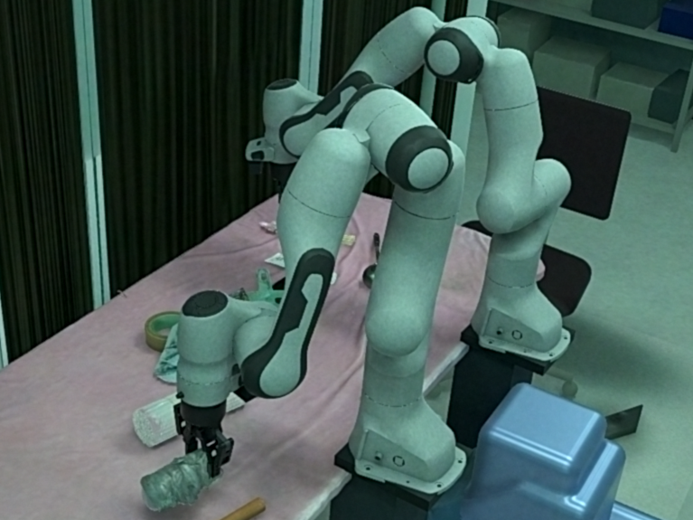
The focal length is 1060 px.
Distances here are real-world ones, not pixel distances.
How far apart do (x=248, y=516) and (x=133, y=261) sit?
55.60 inches

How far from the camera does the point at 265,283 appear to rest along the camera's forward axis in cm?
242.3

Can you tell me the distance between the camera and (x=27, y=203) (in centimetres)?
245.9

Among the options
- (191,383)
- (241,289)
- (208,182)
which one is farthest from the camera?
(208,182)

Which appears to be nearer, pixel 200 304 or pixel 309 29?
pixel 200 304

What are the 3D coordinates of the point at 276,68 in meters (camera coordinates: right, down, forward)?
(-0.197, -0.537, 2.995)

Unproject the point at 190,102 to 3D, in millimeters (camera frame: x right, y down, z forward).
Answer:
(-426, -429, 2921)

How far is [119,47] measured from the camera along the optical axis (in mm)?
2748

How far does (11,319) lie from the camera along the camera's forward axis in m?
2.43

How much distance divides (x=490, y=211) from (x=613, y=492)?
62.9cm

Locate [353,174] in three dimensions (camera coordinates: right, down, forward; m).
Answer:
(0.011, -0.126, 1.561)

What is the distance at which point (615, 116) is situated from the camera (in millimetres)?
3056

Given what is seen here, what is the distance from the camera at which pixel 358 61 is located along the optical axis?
7.211 feet

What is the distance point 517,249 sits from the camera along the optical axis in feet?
7.24

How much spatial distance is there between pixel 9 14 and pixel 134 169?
2.493 ft

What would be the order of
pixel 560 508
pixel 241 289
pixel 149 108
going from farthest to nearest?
1. pixel 149 108
2. pixel 241 289
3. pixel 560 508

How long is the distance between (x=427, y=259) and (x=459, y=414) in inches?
32.55

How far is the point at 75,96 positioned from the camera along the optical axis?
2716 mm

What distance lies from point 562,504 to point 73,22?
1.64 meters

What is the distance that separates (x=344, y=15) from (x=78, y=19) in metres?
0.78

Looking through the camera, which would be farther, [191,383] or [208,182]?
[208,182]

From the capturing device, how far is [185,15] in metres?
2.79

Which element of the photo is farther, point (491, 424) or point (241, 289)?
point (241, 289)
